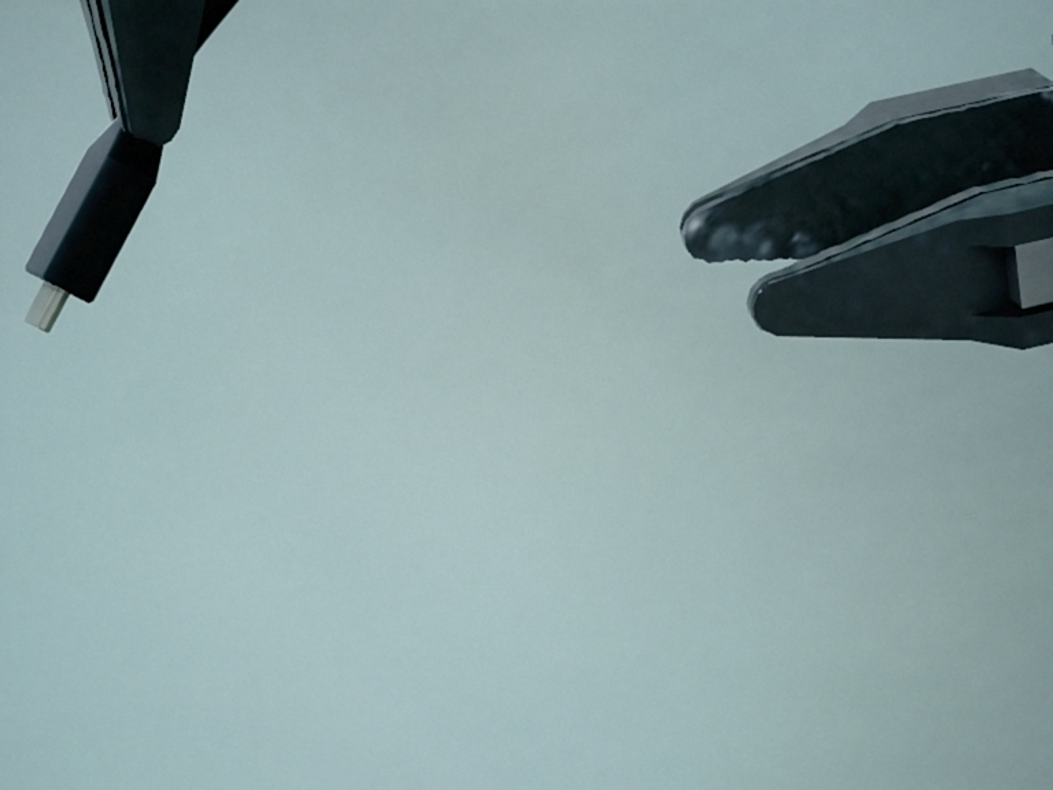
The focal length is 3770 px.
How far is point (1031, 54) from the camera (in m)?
0.714
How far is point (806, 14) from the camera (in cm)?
72.3
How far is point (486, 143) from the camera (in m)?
0.714
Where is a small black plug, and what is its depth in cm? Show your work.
Position in the image: (115, 161)
Opposite edges: (35, 327), (136, 138)
Size in pixels = √((136 − 35)² + (327 − 138)²) = 214 px
Actual size ≈ 3.1 cm
Distance from the camera = focal length × actual size ÷ size in pixels = 3770 × 3.1 ÷ 214 = 54.6 cm
